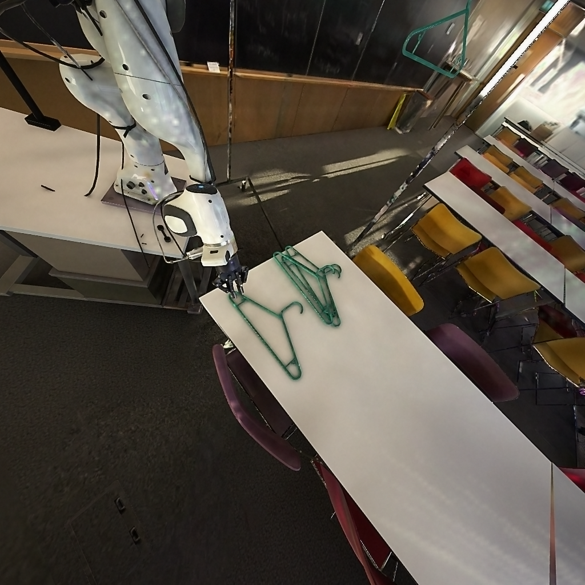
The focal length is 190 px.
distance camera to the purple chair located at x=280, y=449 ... 61.4 centimetres
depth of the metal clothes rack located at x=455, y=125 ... 69.8 centimetres
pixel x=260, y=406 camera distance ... 90.9 centimetres
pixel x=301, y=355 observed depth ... 73.2 centimetres
